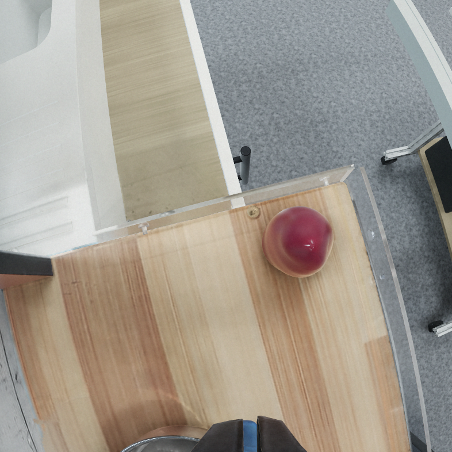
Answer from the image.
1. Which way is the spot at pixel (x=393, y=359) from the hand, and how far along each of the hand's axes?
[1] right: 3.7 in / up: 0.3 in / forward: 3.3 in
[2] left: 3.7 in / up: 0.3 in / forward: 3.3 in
[1]
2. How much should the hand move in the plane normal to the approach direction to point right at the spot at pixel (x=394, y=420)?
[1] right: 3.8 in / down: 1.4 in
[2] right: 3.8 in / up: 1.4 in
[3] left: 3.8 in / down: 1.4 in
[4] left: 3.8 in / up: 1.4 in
[1]
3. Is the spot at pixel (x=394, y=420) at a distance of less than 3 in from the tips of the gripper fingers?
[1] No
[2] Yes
[1]
